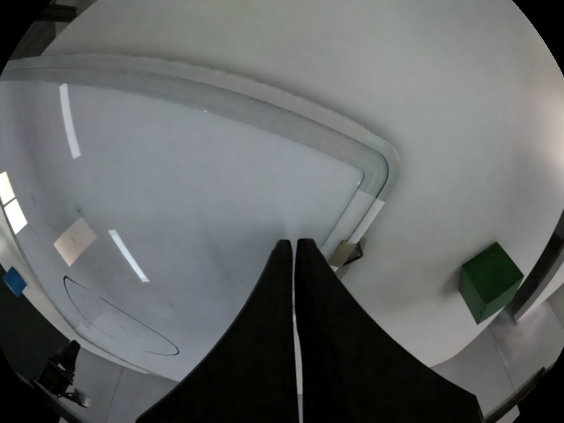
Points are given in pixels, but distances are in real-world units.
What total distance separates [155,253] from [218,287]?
1.84 inches

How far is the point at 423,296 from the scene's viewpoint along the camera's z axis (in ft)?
0.56

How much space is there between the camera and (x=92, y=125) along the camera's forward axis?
0.07 meters

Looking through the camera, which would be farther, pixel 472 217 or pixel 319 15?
pixel 472 217

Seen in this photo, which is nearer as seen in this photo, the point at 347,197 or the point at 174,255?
the point at 347,197

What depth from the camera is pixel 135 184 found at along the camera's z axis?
94 mm

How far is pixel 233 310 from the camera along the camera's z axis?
0.15 meters

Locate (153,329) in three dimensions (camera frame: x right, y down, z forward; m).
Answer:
(-0.137, 0.127, 0.179)

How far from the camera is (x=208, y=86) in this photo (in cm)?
7.1

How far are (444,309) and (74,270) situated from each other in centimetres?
41.0

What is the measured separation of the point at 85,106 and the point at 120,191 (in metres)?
0.05

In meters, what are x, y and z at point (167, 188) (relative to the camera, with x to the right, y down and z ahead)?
(-0.056, -0.011, 0.095)

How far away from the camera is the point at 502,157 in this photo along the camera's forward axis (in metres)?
0.09

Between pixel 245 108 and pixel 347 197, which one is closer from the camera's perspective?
pixel 245 108

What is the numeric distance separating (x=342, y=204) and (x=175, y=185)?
0.08 metres

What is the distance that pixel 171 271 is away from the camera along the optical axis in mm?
126

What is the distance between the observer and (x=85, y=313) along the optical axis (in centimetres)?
19.1
